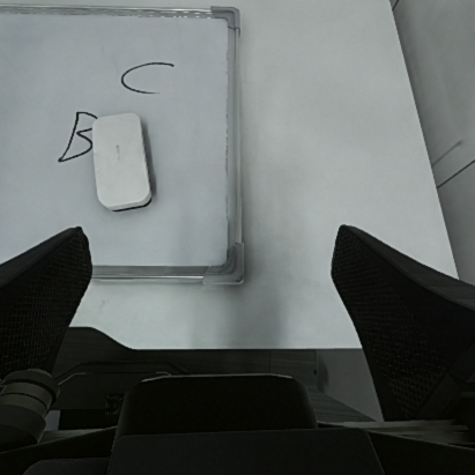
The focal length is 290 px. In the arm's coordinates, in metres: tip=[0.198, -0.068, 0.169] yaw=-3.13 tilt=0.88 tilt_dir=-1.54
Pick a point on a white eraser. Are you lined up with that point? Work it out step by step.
White eraser: pixel (127, 180)
Spot straight below the gripper: (219, 305)
Gap right in the picture ≈ -0.106 m
Gap up in the picture ≈ 0.140 m
Picture right, in the arm's axes = (cos(yaw), sin(yaw)) = (cos(-3.13), sin(-3.13)) = (-1.000, -0.012)
Picture up, in the arm's axes = (-sin(yaw), cos(yaw)) = (0.012, -1.000)
Move = gap right × picture right + gap up × picture up = -0.106 × (-1.000, -0.012) + 0.140 × (0.012, -1.000) = (0.108, -0.139) m
Target = tip + move = (0.198, -0.068) + (0.108, -0.139) = (0.306, -0.207) m
Distance to move = √(0.108² + (-0.139)²) = 0.176 m
Lined up (within 0.02 m)? 0.176 ≥ 0.02, so no
